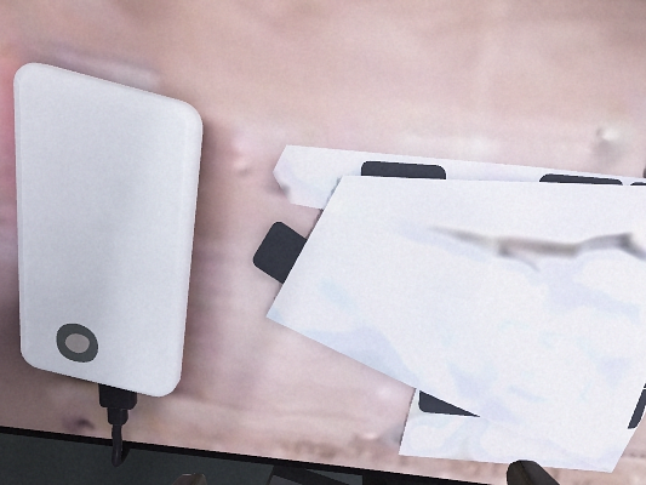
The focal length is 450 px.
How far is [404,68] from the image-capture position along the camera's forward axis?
201 mm

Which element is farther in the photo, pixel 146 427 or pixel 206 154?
pixel 146 427

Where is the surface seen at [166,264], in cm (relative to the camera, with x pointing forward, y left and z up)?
(21.6, 7.4, -1.1)

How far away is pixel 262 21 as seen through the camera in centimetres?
19.9

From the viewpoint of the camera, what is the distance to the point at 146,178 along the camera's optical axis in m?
0.205

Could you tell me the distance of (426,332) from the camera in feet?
0.753

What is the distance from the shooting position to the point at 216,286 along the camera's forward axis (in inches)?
9.30

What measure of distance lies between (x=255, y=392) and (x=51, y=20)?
0.206 metres

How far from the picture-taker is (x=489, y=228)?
211 mm

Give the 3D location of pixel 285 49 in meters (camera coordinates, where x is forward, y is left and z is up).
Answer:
(0.202, 0.017, 0.086)

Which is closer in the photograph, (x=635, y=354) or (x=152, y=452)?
(x=635, y=354)

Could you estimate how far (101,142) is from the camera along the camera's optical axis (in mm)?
202

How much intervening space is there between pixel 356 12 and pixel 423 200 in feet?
0.287

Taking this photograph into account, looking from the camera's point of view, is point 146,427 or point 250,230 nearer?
point 250,230

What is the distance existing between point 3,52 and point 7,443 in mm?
1222

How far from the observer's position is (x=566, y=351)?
23.0cm

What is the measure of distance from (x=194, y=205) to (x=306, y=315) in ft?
0.255
